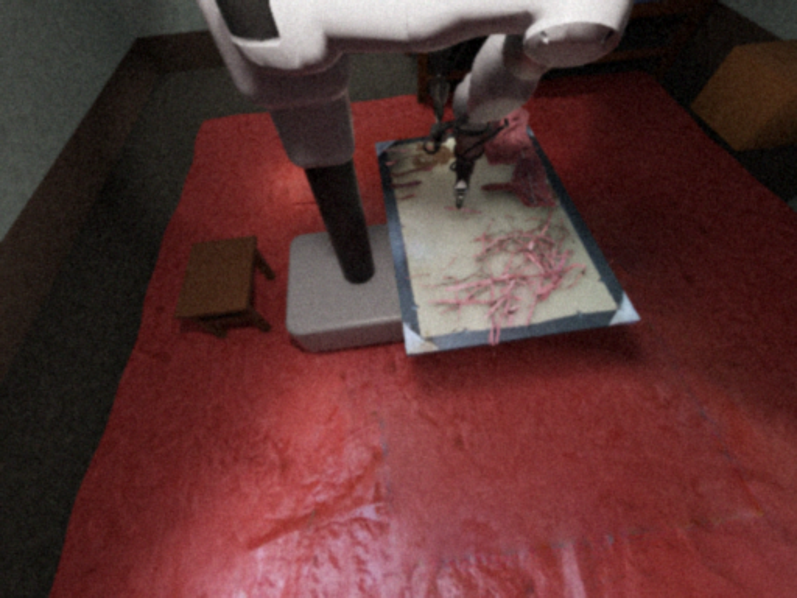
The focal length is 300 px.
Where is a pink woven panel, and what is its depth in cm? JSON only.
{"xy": [519, 176], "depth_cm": 101.8}
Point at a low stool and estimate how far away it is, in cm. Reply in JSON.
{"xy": [198, 301], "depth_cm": 116.0}
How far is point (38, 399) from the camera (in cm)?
127.0
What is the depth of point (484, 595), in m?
0.92
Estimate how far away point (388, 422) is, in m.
1.18
